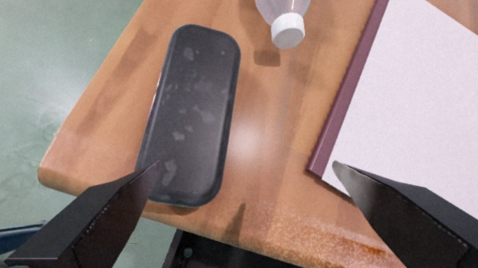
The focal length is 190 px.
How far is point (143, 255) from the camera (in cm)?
76.1
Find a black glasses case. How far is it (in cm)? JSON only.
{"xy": [207, 73], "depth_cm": 15.5}
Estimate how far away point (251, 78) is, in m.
0.20
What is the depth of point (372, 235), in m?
0.19
